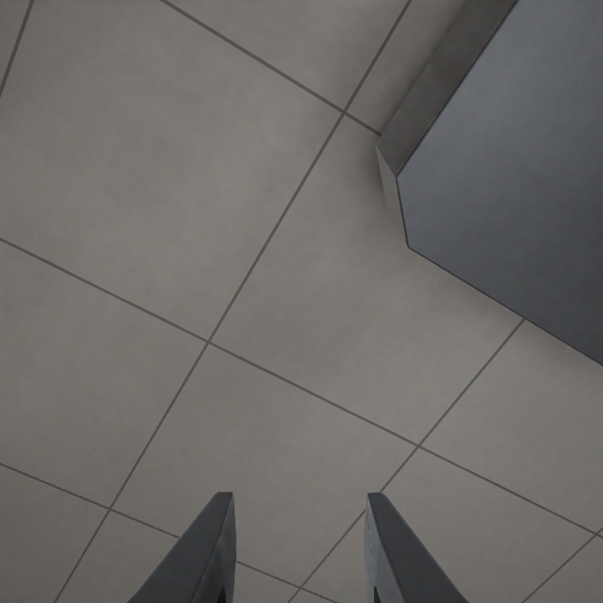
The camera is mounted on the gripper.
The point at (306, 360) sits 105.9 centimeters from the camera.
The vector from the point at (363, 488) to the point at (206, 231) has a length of 60.3 centimeters.
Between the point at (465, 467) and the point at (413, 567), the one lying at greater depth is the point at (465, 467).
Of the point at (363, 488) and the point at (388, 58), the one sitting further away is the point at (363, 488).
